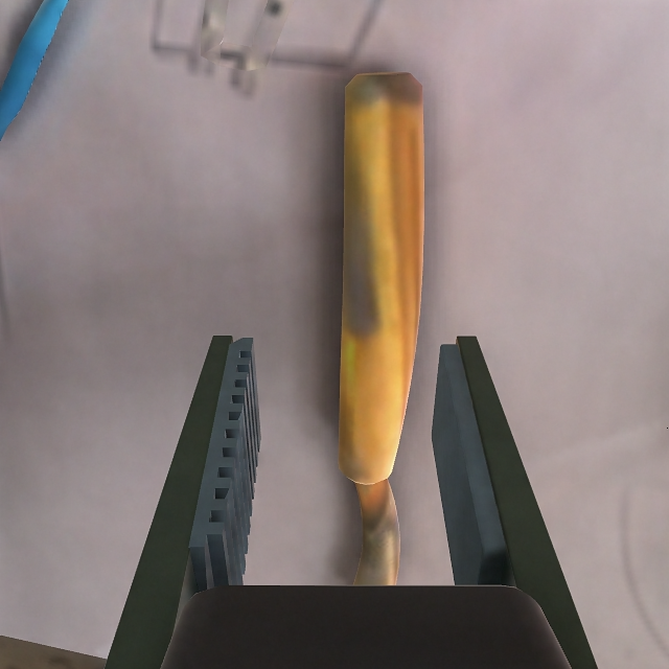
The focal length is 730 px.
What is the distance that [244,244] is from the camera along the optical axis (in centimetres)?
18.1

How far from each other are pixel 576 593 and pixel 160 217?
0.150 meters

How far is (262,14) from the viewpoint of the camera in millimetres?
159

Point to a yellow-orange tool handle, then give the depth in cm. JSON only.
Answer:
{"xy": [378, 170], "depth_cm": 14.9}

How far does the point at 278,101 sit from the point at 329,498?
0.350 ft

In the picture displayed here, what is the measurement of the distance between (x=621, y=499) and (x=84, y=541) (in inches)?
6.29

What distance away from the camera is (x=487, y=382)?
0.392 ft

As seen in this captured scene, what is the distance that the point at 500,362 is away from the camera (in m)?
0.180

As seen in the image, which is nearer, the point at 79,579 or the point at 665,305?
the point at 665,305

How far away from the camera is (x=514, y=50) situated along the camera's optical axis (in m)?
0.152

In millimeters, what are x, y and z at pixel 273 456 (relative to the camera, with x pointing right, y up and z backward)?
(-17, -34, -204)

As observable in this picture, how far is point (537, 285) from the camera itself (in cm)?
17.1

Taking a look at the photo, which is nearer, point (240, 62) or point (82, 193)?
point (240, 62)

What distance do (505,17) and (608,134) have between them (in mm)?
33

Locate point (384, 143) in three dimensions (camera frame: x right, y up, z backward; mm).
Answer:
(10, 38, -146)

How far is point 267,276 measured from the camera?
18.3cm

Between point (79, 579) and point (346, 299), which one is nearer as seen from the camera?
point (346, 299)

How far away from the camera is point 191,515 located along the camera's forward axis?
0.096m
